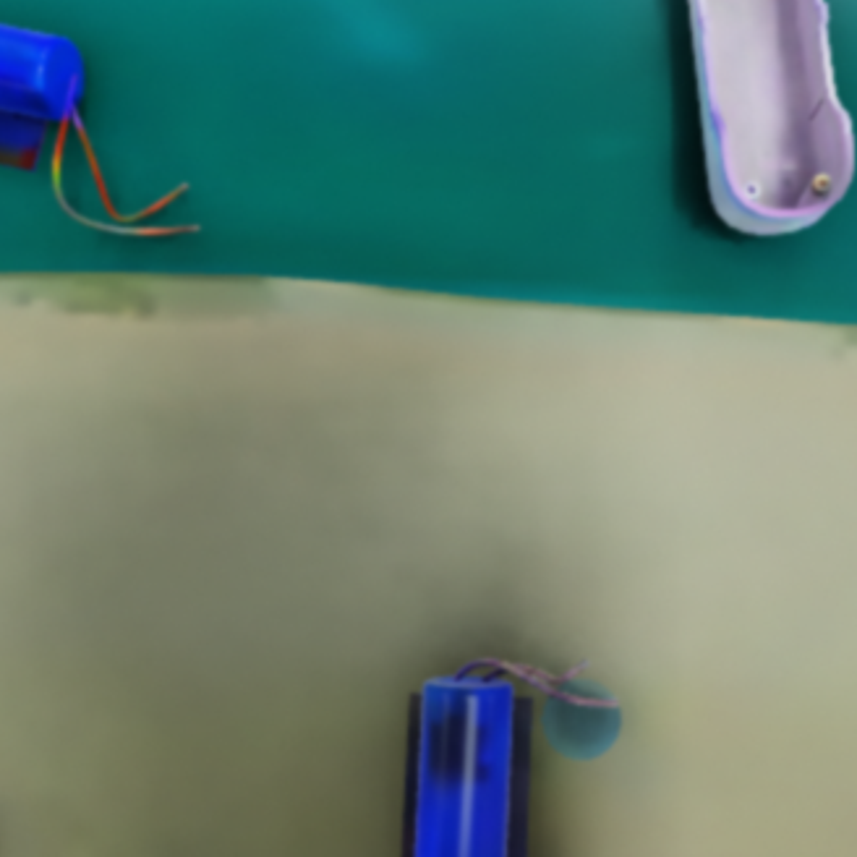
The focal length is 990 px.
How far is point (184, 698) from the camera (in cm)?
21.4
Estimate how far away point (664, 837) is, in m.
0.211
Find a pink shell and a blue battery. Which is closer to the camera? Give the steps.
Pink shell: pixel (800, 150), depth: about 23.3 cm
Blue battery: pixel (468, 743), depth: about 19.5 cm
Comparison: 19.5 < 23.3
Closer to the camera: blue battery
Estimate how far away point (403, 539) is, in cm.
21.7
